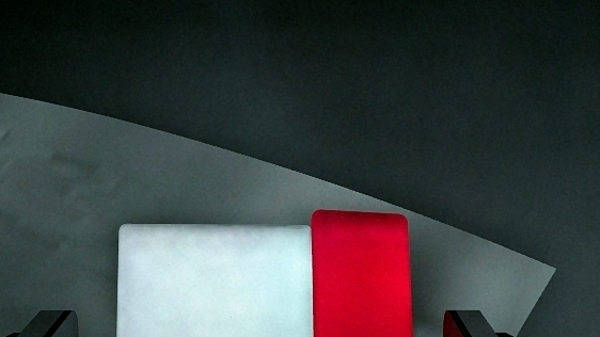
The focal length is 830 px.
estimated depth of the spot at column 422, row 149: 8.2 inches
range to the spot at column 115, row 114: 8.1 inches
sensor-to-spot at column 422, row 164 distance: 8.2 inches
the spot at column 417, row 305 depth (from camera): 7.7 inches
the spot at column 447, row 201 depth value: 8.1 inches
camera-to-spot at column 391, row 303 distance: 7.1 inches
